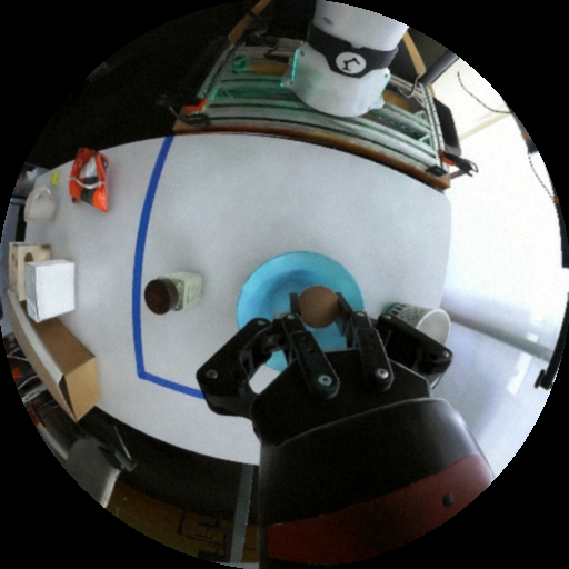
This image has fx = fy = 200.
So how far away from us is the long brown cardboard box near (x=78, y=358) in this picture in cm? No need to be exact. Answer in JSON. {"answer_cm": 27}
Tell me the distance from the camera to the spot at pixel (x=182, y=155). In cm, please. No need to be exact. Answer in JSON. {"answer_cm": 28}
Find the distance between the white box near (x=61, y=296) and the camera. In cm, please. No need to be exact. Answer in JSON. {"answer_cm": 25}
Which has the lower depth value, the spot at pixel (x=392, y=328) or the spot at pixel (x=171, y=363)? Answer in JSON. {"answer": "spot at pixel (x=392, y=328)"}
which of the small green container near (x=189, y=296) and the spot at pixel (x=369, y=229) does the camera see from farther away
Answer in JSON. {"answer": "spot at pixel (x=369, y=229)"}
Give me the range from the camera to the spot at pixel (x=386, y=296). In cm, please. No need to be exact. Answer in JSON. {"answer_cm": 33}
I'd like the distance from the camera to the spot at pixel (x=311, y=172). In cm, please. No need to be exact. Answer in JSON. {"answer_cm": 29}
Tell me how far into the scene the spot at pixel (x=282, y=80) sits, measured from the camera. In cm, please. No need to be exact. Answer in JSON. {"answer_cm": 21}
